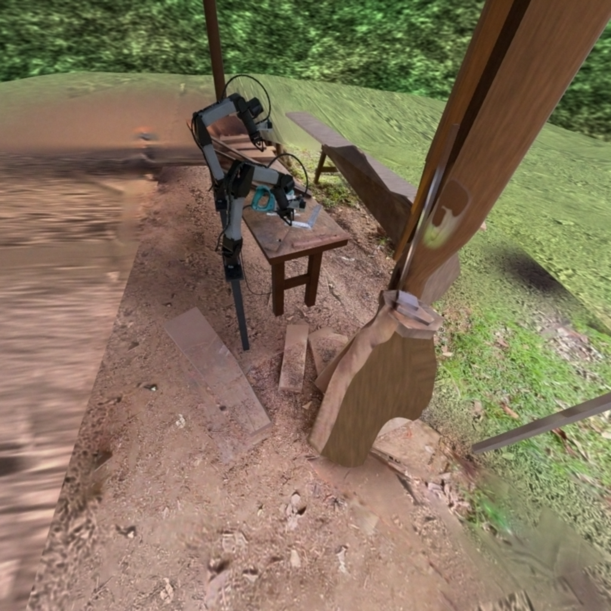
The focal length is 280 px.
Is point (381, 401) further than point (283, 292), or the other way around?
point (283, 292)

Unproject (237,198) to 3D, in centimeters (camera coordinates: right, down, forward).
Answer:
(-27.7, -43.6, 112.7)

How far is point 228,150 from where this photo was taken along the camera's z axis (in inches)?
85.10

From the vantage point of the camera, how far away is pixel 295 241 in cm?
150.8

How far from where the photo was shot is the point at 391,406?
1395 millimetres

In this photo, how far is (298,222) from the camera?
1464 millimetres

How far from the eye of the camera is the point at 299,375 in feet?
5.89

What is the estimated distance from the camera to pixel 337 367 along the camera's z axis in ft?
4.41

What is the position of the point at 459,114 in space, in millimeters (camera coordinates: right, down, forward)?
(454, -563, 811)

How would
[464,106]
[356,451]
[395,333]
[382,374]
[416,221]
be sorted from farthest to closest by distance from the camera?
1. [356,451]
2. [382,374]
3. [395,333]
4. [416,221]
5. [464,106]

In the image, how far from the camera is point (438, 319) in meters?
1.13

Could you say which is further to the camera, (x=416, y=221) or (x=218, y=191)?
(x=218, y=191)

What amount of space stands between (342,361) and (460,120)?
100.6 centimetres

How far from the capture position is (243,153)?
215.4cm

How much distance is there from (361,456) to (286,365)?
69.2 centimetres

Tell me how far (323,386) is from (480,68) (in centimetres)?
159.4

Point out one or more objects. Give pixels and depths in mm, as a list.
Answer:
- short plank (297,345): 1940 mm
- thick wooden slab (370,390): 1350 mm

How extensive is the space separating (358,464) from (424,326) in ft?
2.99
